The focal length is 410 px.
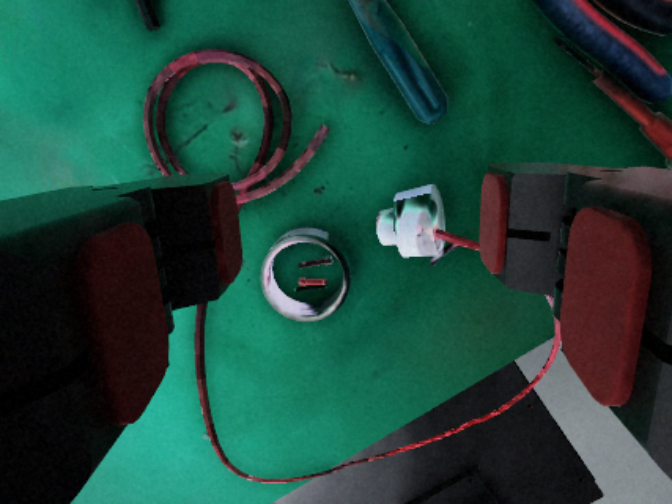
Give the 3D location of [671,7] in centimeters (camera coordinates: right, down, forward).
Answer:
(15.7, -11.5, 18.2)

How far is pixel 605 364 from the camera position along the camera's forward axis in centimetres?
6.8

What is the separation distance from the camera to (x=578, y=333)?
0.079m

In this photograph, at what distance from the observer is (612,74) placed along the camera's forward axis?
20.2cm

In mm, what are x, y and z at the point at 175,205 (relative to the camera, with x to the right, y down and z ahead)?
(-47, -14, 125)

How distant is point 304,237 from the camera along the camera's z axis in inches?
8.77

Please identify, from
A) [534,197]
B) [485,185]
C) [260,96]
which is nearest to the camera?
[534,197]

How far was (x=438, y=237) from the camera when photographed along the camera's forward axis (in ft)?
0.637

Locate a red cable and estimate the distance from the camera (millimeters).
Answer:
[191, 59], 206 millimeters

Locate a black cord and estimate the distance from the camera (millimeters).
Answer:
(148,10), 207 millimeters

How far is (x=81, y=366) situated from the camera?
0.066 meters

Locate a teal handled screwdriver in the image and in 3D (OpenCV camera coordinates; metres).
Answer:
(394, 44), at (0.028, -0.098, 0.192)

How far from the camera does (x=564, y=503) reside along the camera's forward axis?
0.748 metres

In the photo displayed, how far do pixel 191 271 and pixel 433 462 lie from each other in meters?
0.746

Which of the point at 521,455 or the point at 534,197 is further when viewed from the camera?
the point at 521,455

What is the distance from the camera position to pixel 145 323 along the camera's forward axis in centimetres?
8.2

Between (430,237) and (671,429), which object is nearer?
(671,429)

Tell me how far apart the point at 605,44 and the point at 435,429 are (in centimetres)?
67.1

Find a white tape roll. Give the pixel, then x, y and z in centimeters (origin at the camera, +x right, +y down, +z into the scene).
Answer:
[331,304], at (-0.2, 3.0, 23.7)

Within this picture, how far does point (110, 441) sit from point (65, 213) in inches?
1.56

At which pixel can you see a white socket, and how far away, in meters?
(397, 224), 0.198 meters

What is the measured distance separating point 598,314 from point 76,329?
8.6 centimetres
